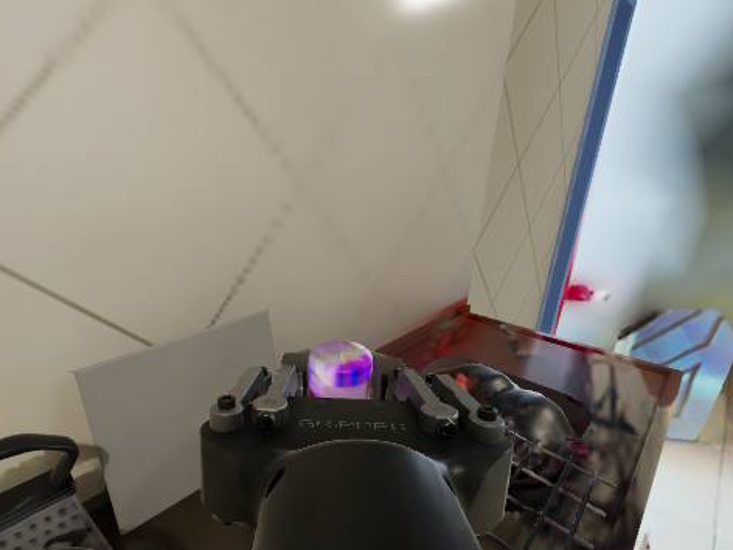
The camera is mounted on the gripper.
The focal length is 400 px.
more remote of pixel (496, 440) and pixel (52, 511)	Pixel (52, 511).
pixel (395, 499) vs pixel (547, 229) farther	Pixel (547, 229).
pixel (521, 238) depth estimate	160.9 centimeters.
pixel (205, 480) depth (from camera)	10.7 centimeters.
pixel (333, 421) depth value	12.1 centimeters.
